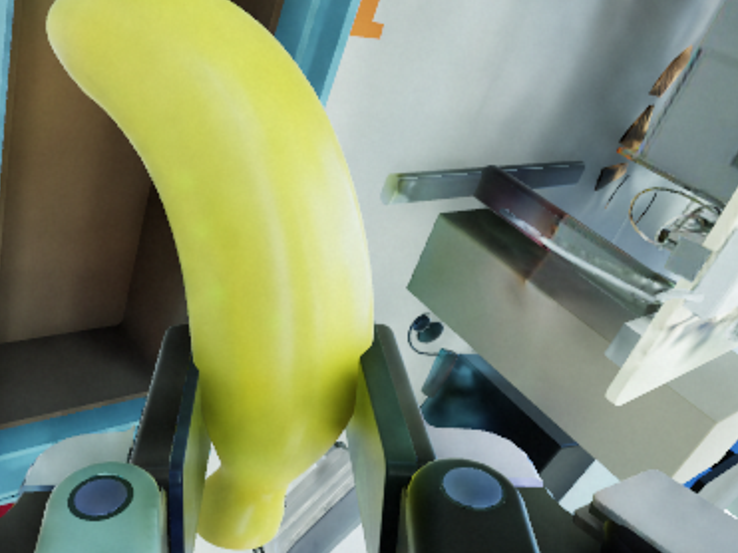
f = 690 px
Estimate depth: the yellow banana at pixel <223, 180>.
The range from the camera to the yellow banana at pixel <223, 180> is 8.8 cm.
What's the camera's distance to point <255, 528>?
Point <255, 528> sits 11.2 cm from the camera.
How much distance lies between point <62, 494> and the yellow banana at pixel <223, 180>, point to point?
In the real scene, point <62, 494> and the yellow banana at pixel <223, 180> are separated by 4.2 cm, point to point.
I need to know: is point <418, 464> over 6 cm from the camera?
yes
